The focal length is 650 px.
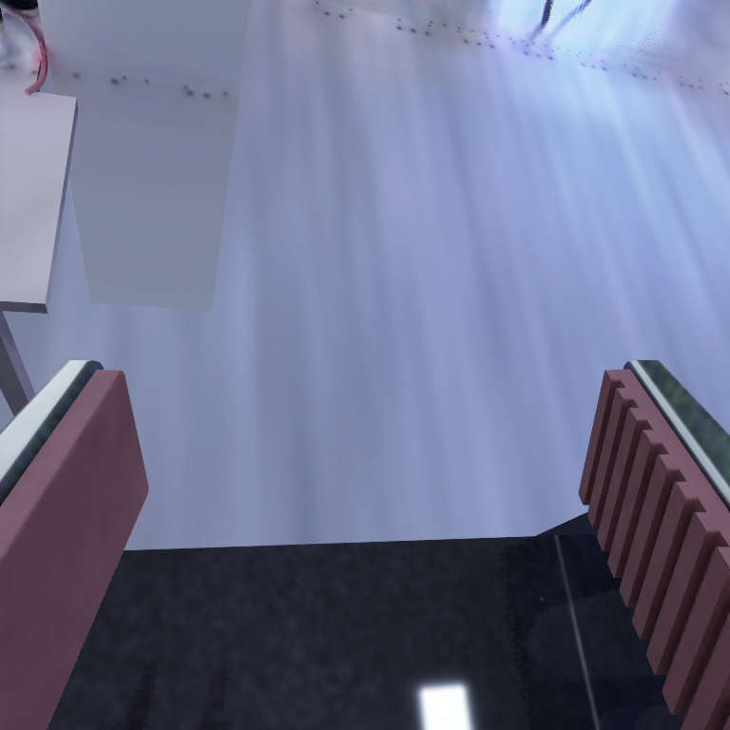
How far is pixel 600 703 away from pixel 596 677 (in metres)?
0.014

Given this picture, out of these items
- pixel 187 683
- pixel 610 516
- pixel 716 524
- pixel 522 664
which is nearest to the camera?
pixel 716 524

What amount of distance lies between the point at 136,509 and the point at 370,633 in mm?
306

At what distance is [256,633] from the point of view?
342 mm

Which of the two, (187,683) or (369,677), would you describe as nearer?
(187,683)

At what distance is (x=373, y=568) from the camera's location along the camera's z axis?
37.4 centimetres

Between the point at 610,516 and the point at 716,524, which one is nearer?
the point at 716,524

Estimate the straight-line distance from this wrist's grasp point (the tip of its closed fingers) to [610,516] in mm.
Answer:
33

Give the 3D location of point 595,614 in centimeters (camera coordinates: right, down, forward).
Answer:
(14.1, 15.3, 39.9)

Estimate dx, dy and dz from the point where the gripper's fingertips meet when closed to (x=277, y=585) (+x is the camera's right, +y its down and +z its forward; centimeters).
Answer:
(-4.8, 11.4, 26.9)

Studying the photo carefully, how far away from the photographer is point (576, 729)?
0.364 meters

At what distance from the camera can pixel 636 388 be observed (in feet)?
0.242

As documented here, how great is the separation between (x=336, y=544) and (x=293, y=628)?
0.169 ft

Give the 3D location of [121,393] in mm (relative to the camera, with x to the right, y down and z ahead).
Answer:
(-29, 3, 77)

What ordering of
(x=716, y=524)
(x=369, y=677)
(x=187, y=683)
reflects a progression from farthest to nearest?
(x=369, y=677)
(x=187, y=683)
(x=716, y=524)

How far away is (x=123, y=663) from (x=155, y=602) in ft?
0.102

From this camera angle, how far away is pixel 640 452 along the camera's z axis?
0.068m

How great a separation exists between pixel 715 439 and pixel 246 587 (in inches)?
12.75

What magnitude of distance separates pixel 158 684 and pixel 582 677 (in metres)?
0.237

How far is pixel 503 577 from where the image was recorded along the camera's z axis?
15.48 inches

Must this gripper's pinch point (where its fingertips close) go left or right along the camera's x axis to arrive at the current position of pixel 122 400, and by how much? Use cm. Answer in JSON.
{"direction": "left", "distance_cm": 2.9}

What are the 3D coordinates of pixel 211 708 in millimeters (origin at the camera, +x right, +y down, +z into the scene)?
(-76, 170, 321)

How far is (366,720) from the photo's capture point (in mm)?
337

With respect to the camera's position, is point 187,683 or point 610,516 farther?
point 187,683

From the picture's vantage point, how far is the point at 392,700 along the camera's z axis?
34.5 centimetres

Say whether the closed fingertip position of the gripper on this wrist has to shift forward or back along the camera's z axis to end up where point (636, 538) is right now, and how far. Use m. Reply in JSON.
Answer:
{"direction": "back", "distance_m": 0.018}

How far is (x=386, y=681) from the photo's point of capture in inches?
13.72
